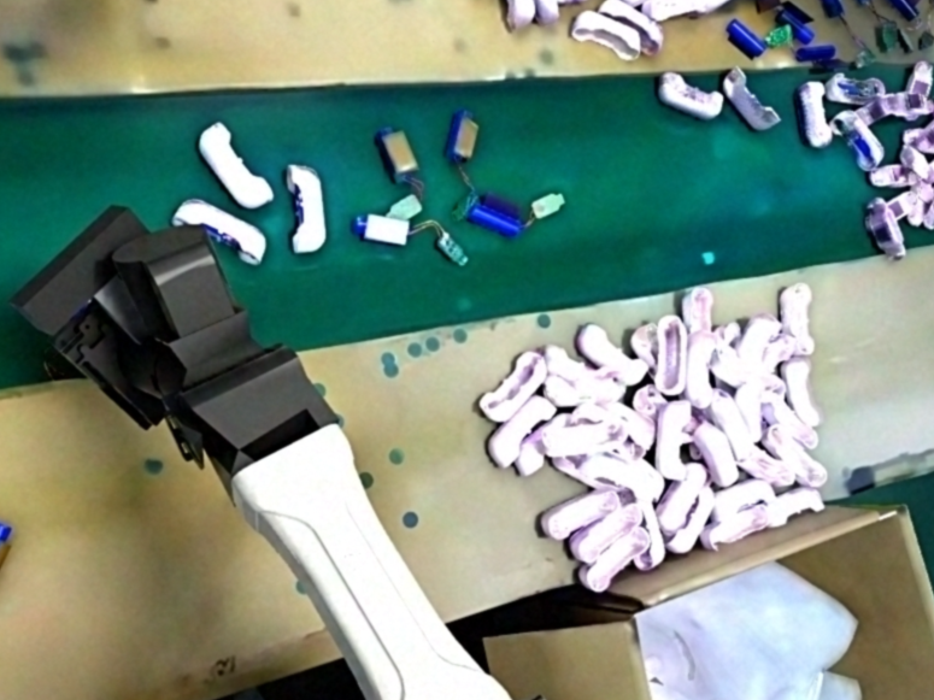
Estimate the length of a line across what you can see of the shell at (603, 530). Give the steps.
True size ≈ 9.4 cm
Endpoints: (573, 555), (637, 504)
Size in pixels = √((637 − 573)² + (555 − 504)²) = 82 px
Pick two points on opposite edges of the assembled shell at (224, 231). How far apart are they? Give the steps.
True size ≈ 9.0 cm
Endpoints: (179, 208), (263, 251)
Size in pixels = √((263 − 179)² + (251 − 208)²) = 94 px
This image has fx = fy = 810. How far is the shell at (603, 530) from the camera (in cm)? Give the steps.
Depth = focal length × true size / size in pixels = 810 × 9.4 / 82 = 92.9 cm
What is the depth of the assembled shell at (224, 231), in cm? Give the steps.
Depth = focal length × true size / size in pixels = 810 × 9.0 / 94 = 77.6 cm
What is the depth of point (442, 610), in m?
0.843
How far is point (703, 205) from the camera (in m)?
1.062
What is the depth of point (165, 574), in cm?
75.5
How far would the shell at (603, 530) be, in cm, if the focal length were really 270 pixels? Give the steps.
Depth = focal length × true size / size in pixels = 270 × 9.4 / 82 = 31.0 cm
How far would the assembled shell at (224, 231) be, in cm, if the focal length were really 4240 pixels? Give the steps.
Depth = focal length × true size / size in pixels = 4240 × 9.0 / 94 = 406.0 cm
